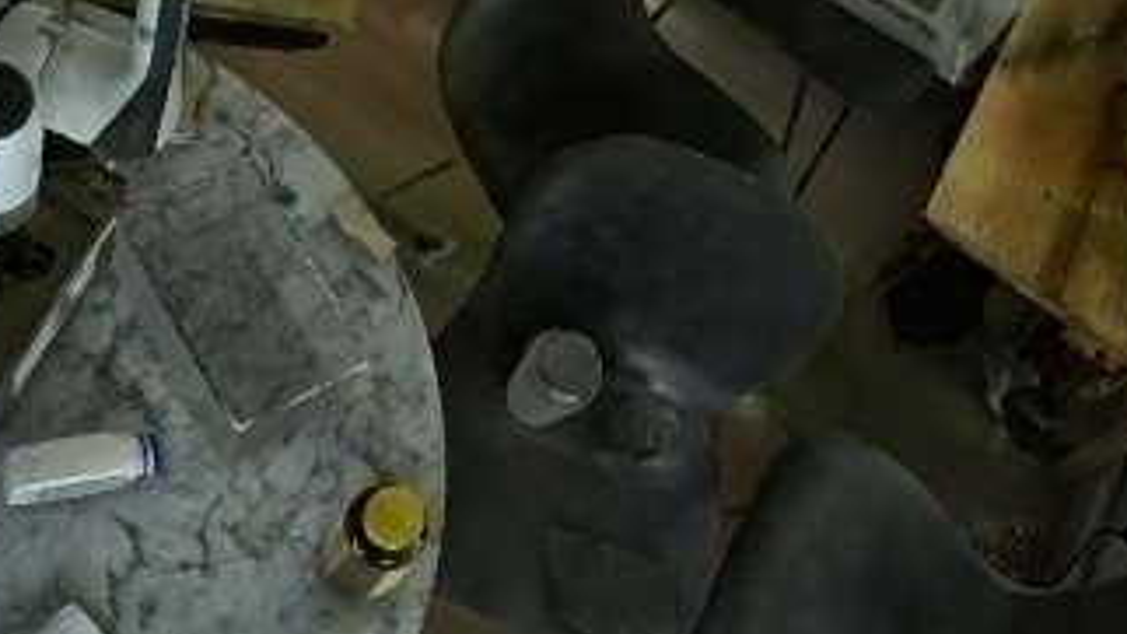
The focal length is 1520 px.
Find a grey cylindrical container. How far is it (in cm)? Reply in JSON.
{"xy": [551, 362], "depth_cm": 197.3}
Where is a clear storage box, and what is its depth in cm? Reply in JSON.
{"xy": [183, 267], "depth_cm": 159.2}
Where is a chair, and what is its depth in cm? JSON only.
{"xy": [890, 600], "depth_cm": 199.0}
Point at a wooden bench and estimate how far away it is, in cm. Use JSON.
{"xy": [1100, 257], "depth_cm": 236.7}
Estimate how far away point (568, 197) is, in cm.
186.4
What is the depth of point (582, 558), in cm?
186.3
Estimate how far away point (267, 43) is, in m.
1.877
